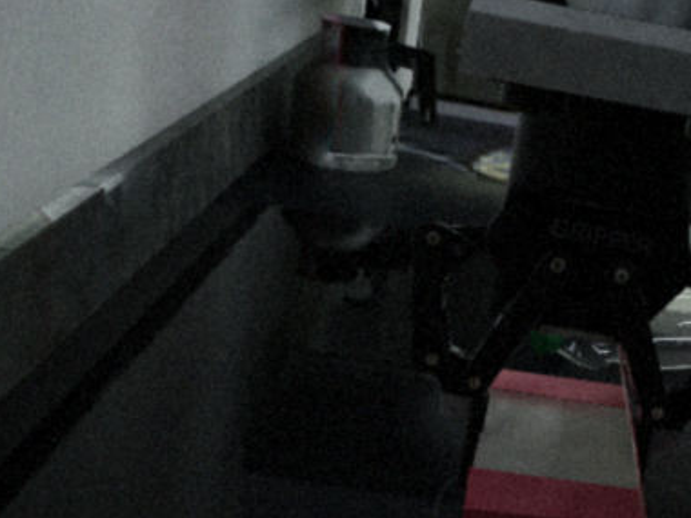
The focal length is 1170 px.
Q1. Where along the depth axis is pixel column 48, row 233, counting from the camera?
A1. Maybe 928 mm.

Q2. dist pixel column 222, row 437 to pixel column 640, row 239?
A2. Around 463 mm, point to point.

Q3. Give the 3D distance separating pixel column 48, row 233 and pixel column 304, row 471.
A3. 275 mm

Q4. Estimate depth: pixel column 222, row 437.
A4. It's 844 mm away.

